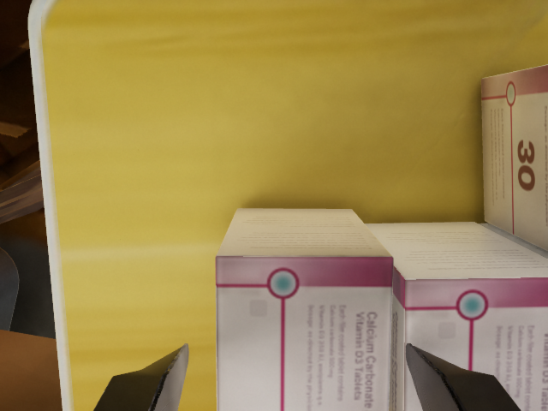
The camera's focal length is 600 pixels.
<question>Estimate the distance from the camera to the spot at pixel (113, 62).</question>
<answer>25.4 cm</answer>
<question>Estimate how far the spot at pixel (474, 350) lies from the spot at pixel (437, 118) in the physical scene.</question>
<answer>11.6 cm</answer>
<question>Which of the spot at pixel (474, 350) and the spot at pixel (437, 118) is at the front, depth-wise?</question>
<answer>the spot at pixel (474, 350)</answer>
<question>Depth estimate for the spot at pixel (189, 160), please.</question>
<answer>26.0 cm</answer>
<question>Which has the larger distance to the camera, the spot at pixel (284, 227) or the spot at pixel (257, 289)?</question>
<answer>the spot at pixel (284, 227)</answer>
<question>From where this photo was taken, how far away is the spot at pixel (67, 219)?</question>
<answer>26.4 cm</answer>
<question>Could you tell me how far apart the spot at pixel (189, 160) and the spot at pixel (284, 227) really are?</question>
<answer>6.6 cm</answer>
